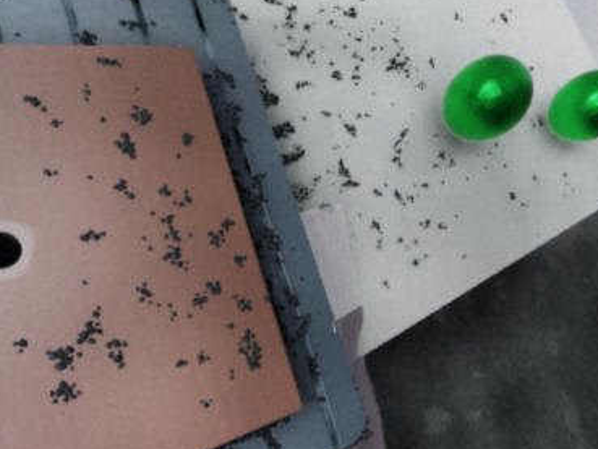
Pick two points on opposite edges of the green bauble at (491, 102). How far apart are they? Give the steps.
Physical size ≈ 3.6 cm
Edge pixels: (460, 71), (515, 126)
Size in the image = sqrt((515 - 460)^2 + (126 - 71)^2) = 78 px
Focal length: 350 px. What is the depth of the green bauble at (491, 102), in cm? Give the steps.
Depth = focal length * physical size / size in the image = 350 * 3.6 / 78 = 16.2 cm
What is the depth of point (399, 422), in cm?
90.2
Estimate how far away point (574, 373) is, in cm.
116.6
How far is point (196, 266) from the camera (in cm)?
9.2
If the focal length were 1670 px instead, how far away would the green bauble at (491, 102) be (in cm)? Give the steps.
Depth = focal length * physical size / size in the image = 1670 * 3.6 / 78 = 77.1 cm
